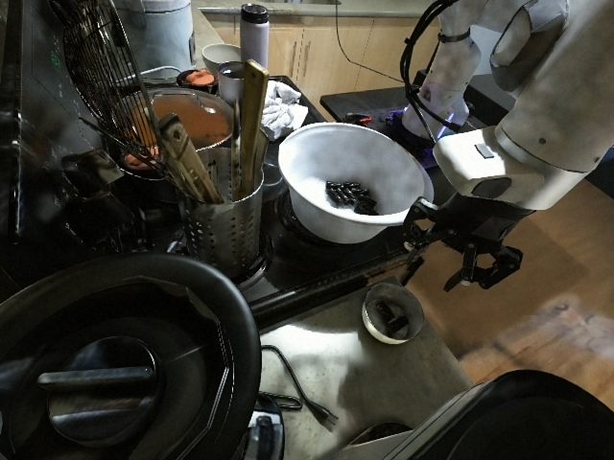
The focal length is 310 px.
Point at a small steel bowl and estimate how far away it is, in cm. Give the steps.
Pixel: (403, 307)
Endpoints: (362, 313), (423, 313)
Apparent span = 423 - 362 = 61 px
True span ~ 11.5 cm
Distance = focal length * true span / apparent span = 310 * 11.5 / 61 = 58.4 cm
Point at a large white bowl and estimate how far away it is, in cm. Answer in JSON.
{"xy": [306, 157], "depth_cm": 66.0}
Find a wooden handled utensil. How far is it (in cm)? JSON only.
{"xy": [251, 105], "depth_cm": 34.6}
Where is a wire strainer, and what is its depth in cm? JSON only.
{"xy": [75, 78], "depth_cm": 28.5}
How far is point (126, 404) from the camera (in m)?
0.160
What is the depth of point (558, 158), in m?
0.256
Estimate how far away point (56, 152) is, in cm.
32.8
